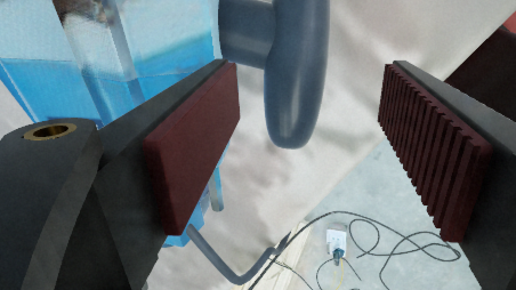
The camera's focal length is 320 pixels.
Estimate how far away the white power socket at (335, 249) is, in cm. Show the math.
True size ≈ 15.6 cm
Opposite edges: (335, 264), (337, 223)
Size in pixels = √((337 − 335)² + (264 − 223)²) = 41 px
Distance from the camera = focal length × true size ÷ size in pixels = 320 × 15.6 ÷ 41 = 121.8 cm
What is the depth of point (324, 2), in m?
0.157
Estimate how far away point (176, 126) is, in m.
0.061
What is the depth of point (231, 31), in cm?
15.8
